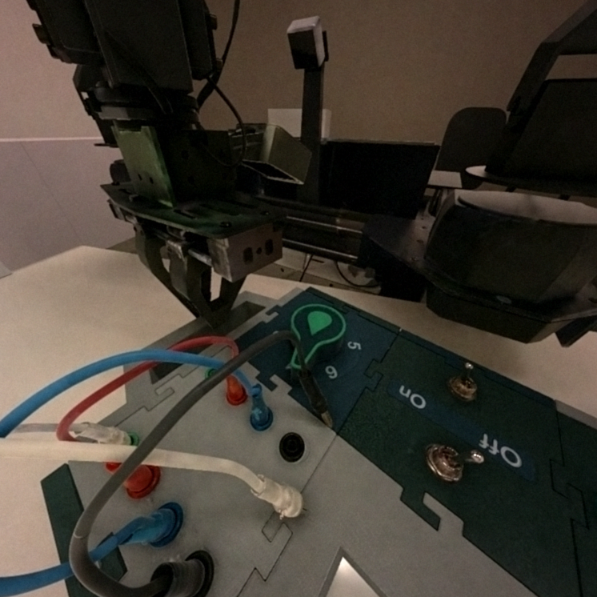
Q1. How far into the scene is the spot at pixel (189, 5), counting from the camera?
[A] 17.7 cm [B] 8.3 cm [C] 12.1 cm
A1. B

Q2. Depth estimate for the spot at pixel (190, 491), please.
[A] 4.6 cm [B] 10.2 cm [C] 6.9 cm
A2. B

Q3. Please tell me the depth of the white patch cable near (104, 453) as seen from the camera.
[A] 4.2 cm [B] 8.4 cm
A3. A

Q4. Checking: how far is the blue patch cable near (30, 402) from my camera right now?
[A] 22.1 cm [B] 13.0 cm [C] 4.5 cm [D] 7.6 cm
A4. C

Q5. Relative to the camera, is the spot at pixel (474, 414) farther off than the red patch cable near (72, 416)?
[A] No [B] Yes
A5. B

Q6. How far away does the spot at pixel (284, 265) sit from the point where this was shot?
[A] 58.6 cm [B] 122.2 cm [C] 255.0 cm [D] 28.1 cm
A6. A

